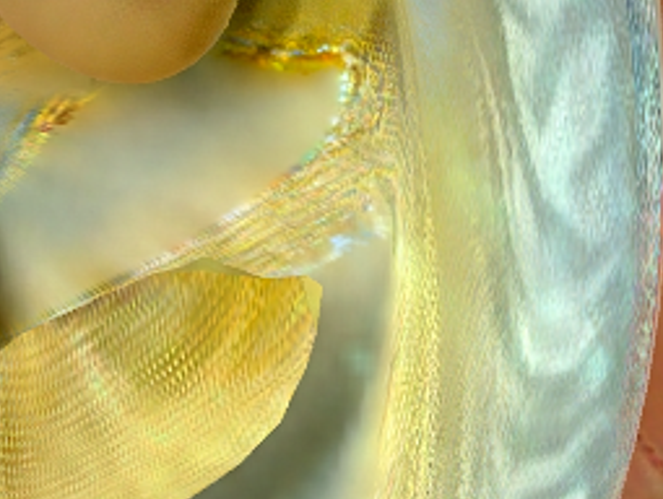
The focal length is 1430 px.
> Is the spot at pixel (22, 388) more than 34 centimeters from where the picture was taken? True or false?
false
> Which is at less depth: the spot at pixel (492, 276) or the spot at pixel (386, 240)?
the spot at pixel (492, 276)
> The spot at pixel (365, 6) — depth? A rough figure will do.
26 centimeters
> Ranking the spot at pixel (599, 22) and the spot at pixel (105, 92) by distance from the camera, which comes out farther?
the spot at pixel (105, 92)
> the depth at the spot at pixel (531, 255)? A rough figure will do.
15 centimeters
